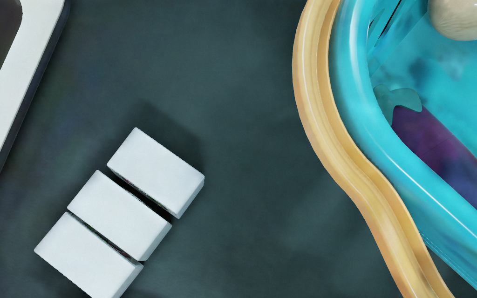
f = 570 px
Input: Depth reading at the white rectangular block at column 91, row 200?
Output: 23.6 centimeters
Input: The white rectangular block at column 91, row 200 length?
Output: 4.2 centimeters
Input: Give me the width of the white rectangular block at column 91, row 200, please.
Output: 2.0 centimeters
